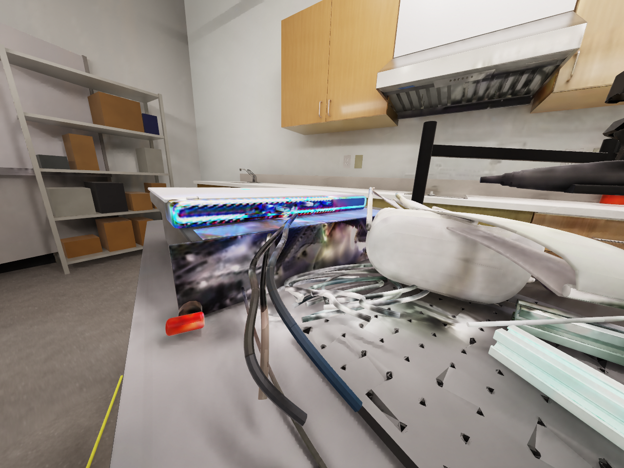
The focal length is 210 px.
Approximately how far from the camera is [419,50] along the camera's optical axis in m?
1.19

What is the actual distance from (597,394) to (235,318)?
0.932 feet

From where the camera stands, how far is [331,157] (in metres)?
1.99

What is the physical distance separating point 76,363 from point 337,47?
2.41m

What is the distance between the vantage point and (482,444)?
12.1 centimetres

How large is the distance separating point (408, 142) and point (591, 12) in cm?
88.0

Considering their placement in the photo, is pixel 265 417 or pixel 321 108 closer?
pixel 265 417

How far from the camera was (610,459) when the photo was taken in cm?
11.6

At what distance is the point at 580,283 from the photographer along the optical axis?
5.06 inches

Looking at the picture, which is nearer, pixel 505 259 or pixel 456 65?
pixel 505 259

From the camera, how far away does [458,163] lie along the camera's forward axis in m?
1.47

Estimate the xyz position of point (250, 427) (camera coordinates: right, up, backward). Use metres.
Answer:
(-0.040, -0.125, -0.134)

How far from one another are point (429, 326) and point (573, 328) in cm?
11.9

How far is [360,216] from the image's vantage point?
1.292ft

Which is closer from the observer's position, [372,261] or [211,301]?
[211,301]

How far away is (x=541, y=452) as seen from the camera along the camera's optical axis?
12.2 cm

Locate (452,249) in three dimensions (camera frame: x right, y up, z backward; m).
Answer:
(0.161, -0.018, -0.238)
